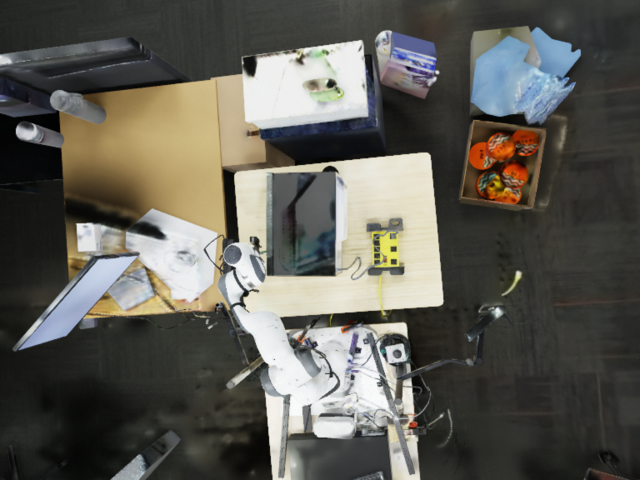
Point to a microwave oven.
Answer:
(308,241)

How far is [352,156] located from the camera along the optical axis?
11.421 ft

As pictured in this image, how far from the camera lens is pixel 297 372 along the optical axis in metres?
1.92

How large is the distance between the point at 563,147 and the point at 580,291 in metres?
0.83

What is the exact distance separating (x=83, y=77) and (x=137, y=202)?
2.121ft

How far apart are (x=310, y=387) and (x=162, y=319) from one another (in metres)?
1.95

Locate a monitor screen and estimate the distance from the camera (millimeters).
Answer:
[83, 288], 2519 millimeters

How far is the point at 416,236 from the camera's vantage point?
2575 mm

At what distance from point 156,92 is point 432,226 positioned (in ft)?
4.97

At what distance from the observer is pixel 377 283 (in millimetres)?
2603

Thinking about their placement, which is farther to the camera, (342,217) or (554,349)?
(554,349)

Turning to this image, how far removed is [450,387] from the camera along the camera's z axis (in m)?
3.39

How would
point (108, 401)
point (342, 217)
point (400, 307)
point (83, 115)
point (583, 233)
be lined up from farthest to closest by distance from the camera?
point (108, 401)
point (583, 233)
point (83, 115)
point (400, 307)
point (342, 217)

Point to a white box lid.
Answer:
[270, 73]

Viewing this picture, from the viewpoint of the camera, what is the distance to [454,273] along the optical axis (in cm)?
338.5

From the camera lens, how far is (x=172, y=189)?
286.4cm

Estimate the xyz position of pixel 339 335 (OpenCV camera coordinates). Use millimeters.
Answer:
(89, 436, 2631)

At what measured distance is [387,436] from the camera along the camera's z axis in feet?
8.39

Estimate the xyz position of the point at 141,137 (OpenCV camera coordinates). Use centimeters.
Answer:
(-89.7, -51.6, 288.9)

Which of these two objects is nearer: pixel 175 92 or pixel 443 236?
pixel 175 92
